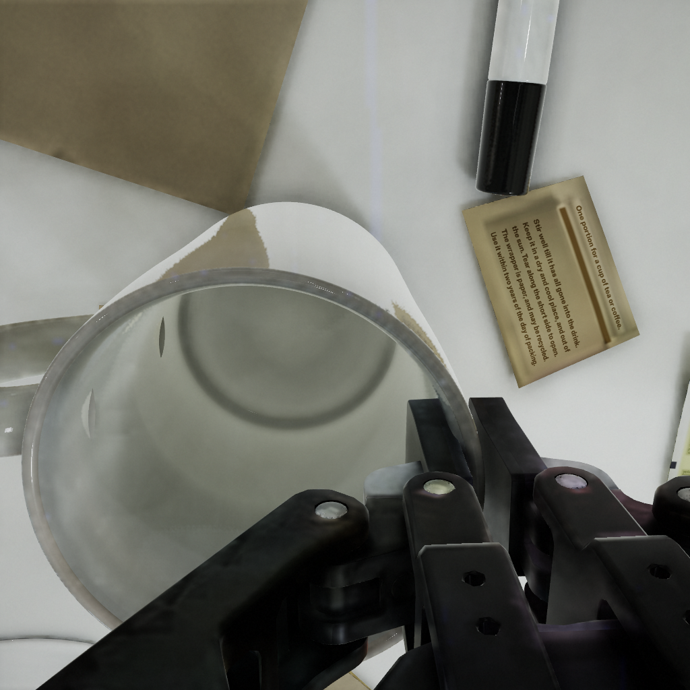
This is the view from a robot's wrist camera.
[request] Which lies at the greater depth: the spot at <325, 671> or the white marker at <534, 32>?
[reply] white marker at <534, 32>
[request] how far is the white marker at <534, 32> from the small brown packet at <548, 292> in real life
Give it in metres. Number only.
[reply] 0.089
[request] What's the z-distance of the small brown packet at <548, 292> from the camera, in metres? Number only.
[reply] 0.273
